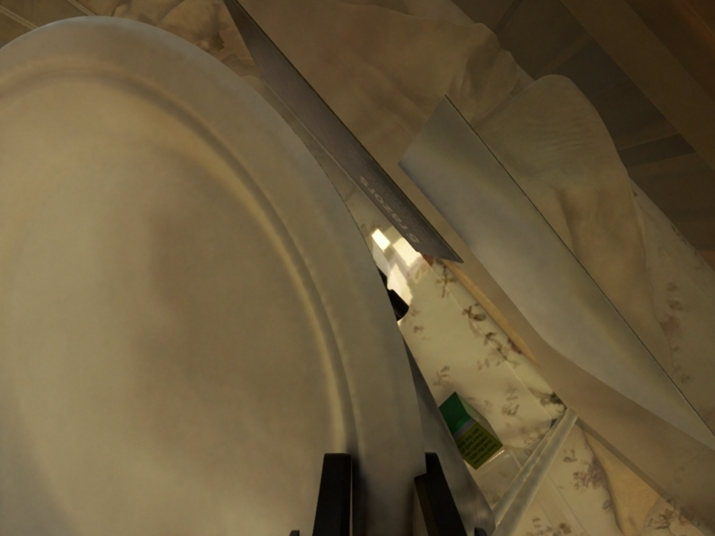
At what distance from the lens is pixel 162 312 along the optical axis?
4.51 inches

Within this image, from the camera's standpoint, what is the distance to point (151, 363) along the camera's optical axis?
0.119 meters

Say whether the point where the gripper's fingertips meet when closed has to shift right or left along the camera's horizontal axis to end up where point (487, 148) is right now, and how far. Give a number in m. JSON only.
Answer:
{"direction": "right", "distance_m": 0.032}

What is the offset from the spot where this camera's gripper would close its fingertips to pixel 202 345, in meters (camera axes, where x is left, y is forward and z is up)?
(0.061, 0.035, 0.025)

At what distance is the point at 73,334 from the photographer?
0.445 feet

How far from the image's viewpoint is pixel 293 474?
0.325 feet

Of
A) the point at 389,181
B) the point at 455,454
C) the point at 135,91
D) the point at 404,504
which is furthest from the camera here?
the point at 455,454

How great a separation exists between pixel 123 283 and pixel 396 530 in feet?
0.414

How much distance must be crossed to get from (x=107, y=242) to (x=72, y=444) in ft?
0.331

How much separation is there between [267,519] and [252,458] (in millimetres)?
22

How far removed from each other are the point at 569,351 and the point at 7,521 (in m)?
0.294

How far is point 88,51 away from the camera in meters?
0.085

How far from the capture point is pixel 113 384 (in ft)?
0.421

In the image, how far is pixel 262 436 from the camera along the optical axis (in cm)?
10.2

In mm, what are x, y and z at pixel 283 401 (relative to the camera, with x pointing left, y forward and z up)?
(24, 98, -43)

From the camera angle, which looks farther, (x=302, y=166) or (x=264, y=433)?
(x=264, y=433)

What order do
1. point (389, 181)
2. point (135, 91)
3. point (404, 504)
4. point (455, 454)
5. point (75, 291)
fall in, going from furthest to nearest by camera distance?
point (455, 454)
point (389, 181)
point (75, 291)
point (135, 91)
point (404, 504)

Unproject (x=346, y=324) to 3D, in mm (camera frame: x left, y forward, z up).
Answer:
(2, 64, -12)

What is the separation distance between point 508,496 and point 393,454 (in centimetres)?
29.7

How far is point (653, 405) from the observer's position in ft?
0.397

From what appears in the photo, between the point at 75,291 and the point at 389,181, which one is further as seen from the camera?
the point at 389,181

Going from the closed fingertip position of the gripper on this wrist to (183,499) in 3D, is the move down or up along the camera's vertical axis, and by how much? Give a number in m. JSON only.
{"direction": "down", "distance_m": 0.037}

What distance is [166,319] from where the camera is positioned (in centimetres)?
11.4

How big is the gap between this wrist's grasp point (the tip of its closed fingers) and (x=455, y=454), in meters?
0.176

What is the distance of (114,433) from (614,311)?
0.197m

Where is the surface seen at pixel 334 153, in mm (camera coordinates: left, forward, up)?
(19, 253, 95)

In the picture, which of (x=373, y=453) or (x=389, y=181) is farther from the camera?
(x=389, y=181)
